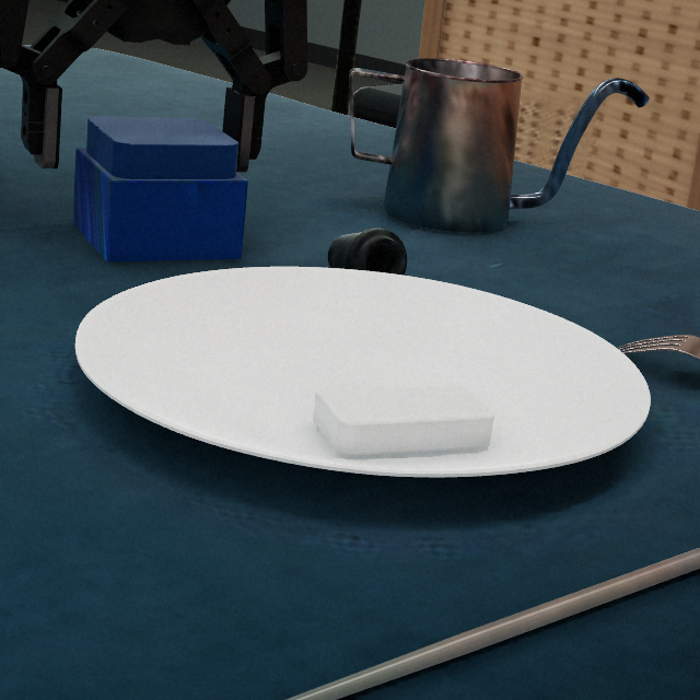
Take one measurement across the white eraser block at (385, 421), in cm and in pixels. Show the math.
Actual span: about 6.1 cm
Opposite edges: (315, 423), (494, 418)
Span in the image = sqrt((494 - 315)^2 + (423 - 418)^2) = 179 px
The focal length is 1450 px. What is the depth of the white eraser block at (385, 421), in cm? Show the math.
Distance = focal length * actual span / span in the image = 1450 * 6.1 / 179 = 49.4 cm
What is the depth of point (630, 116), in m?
1.637
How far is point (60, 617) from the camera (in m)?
0.369
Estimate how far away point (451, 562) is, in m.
0.420
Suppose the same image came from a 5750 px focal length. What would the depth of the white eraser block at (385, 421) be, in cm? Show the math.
Distance = focal length * actual span / span in the image = 5750 * 6.1 / 179 = 195.9 cm
